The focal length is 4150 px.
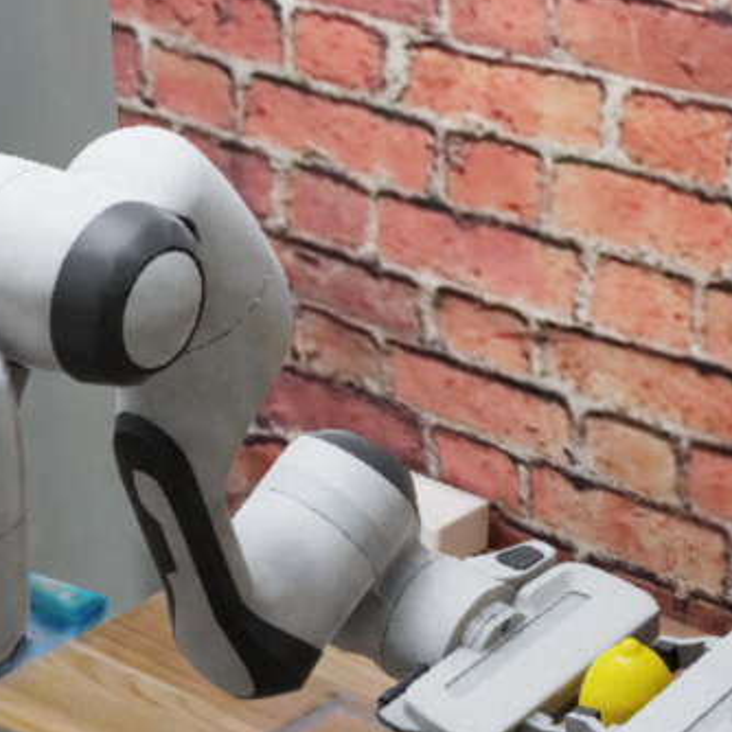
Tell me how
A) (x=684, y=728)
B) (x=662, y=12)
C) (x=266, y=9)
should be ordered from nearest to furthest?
(x=684, y=728) < (x=662, y=12) < (x=266, y=9)

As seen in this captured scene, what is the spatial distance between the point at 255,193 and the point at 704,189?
440 millimetres

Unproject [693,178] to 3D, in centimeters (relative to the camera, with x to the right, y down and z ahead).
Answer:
(24.5, -14.0, 311.5)

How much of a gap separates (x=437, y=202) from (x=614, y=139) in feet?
0.59

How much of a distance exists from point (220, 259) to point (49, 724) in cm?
83.9

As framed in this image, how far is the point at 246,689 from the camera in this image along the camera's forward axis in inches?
102.17

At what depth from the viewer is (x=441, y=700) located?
2.59 metres

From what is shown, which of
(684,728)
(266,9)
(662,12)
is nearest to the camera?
(684,728)

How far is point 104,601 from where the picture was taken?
4.12 m

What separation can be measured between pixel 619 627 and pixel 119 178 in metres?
0.51

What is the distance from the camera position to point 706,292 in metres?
3.14

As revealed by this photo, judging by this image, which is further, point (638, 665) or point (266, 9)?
point (266, 9)

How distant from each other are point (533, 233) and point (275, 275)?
0.80 metres

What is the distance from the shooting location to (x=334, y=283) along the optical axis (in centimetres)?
337.3

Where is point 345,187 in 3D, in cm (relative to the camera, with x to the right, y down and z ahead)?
(-1.7, -14.3, 331.6)

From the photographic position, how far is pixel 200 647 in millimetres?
2586

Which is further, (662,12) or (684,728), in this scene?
(662,12)

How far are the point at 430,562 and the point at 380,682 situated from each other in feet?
1.79

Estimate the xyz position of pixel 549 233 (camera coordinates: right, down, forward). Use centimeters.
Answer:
(14.1, -10.2, 320.7)

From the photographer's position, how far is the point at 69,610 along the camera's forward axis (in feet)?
13.44

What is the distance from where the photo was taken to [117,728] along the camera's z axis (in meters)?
3.14

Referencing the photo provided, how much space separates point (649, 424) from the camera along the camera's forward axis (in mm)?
3223
